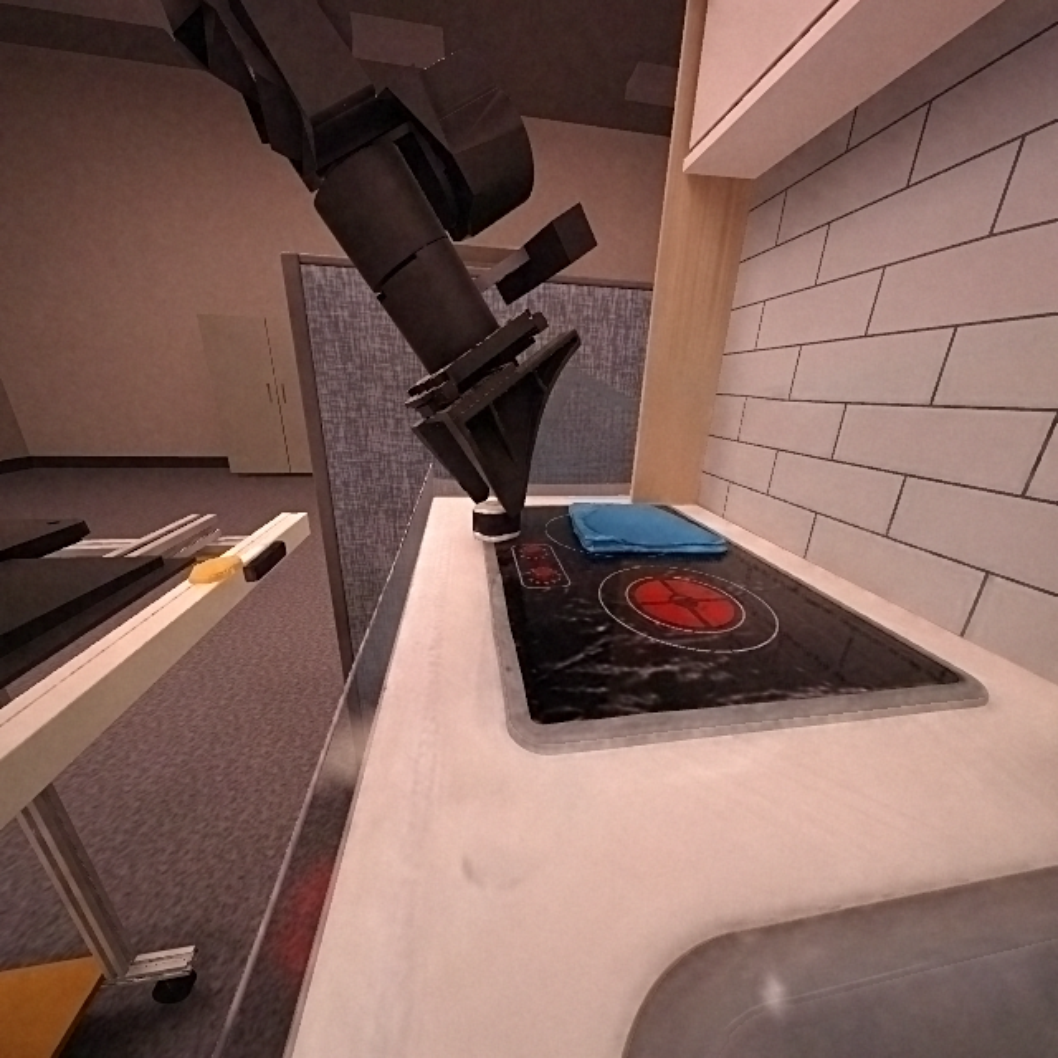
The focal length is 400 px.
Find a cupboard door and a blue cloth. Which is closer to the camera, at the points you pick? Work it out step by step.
Cupboard door: pixel (724, 68), depth ≈ 27.3 cm
Blue cloth: pixel (653, 533), depth ≈ 30.1 cm
Compare the depths: 27.3 < 30.1
Answer: cupboard door
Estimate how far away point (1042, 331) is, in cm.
17.1
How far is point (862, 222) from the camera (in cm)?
24.6
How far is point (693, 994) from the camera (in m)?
0.07
